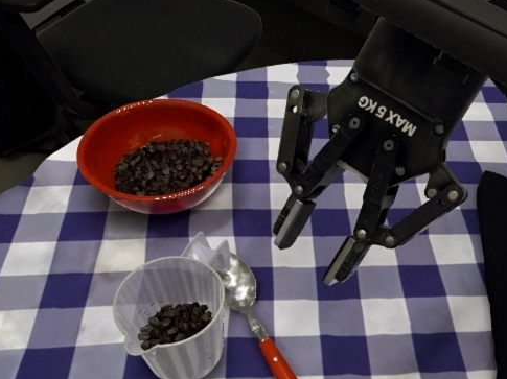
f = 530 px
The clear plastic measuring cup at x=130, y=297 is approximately 9 centimeters in width.
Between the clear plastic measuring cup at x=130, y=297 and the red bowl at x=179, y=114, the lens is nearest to the clear plastic measuring cup.
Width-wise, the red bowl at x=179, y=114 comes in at 16 centimeters.
